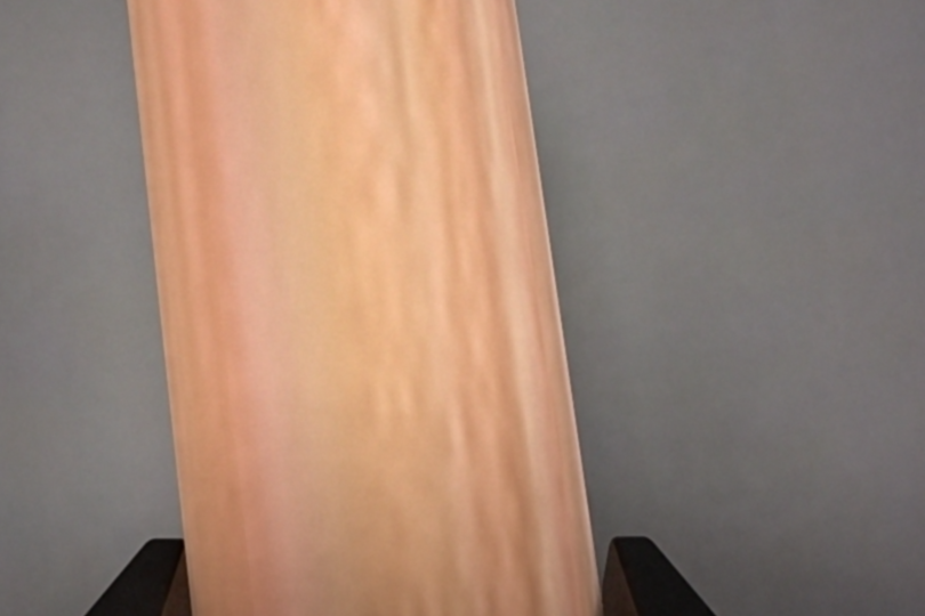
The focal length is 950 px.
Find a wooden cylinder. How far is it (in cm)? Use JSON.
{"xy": [427, 253], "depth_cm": 8.6}
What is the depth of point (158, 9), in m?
0.09
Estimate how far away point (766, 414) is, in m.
0.20
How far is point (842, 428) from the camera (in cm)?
20.0
